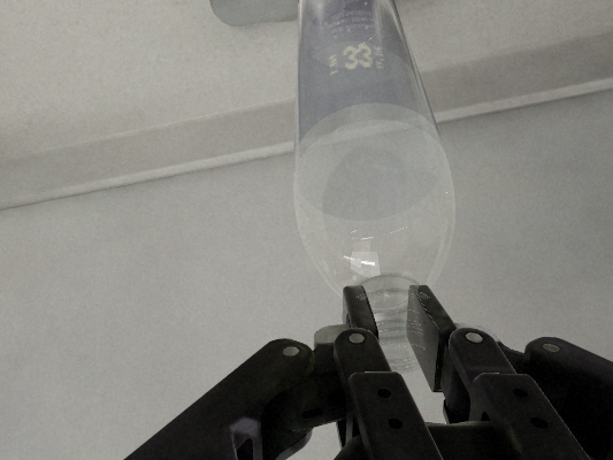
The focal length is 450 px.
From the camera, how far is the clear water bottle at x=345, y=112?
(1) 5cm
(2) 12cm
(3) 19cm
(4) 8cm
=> (3) 19cm
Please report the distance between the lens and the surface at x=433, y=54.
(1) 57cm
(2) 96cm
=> (1) 57cm
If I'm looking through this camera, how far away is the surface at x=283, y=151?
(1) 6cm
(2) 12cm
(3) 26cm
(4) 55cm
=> (4) 55cm
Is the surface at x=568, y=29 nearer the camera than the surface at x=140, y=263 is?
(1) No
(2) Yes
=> (1) No
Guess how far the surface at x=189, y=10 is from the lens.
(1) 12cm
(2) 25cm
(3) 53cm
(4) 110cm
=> (3) 53cm
